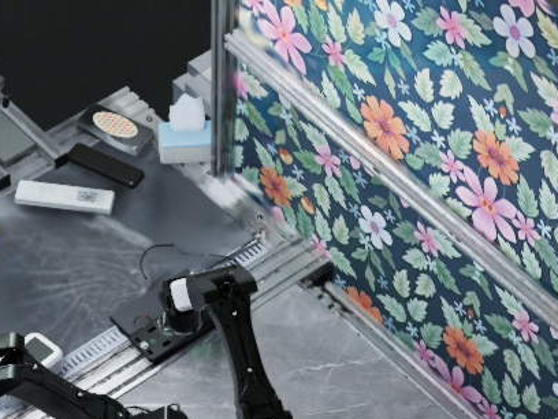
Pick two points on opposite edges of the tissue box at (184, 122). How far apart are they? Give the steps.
Physical size ~ 13.6 cm
Edge pixels: (184, 93), (184, 162)
Size in the image = 162 - 93 = 69 px
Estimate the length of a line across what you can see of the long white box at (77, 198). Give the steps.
Physical size ~ 18.6 cm
Edge pixels: (16, 191), (113, 203)
Size in the image = sqrt((113 - 16)**2 + (203 - 191)**2) = 98 px
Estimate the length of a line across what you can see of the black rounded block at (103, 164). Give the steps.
Physical size ~ 15.8 cm
Edge pixels: (69, 149), (140, 181)
Size in the image = sqrt((140 - 69)**2 + (181 - 149)**2) = 78 px
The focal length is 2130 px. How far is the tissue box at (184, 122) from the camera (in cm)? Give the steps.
Distance from the camera = focal length * physical size / size in the image = 2130 * 13.6 / 69 = 419.8 cm
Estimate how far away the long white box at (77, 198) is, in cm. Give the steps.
Distance from the camera = focal length * physical size / size in the image = 2130 * 18.6 / 98 = 404.3 cm
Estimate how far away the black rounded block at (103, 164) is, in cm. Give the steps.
Distance from the camera = focal length * physical size / size in the image = 2130 * 15.8 / 78 = 431.5 cm
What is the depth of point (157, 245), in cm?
400.0
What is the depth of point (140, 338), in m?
3.858
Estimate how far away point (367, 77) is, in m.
3.622
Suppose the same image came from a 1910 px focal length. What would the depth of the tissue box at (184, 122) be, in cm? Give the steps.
Distance from the camera = focal length * physical size / size in the image = 1910 * 13.6 / 69 = 376.5 cm
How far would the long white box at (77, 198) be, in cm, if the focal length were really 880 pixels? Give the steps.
Distance from the camera = focal length * physical size / size in the image = 880 * 18.6 / 98 = 167.0 cm
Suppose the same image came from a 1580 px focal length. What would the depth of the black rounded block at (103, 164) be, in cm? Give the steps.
Distance from the camera = focal length * physical size / size in the image = 1580 * 15.8 / 78 = 320.1 cm
